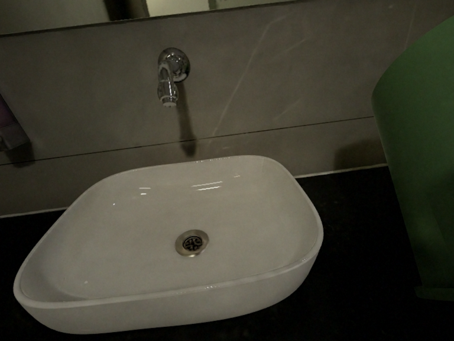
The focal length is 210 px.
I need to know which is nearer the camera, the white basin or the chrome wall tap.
the white basin
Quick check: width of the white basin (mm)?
450mm
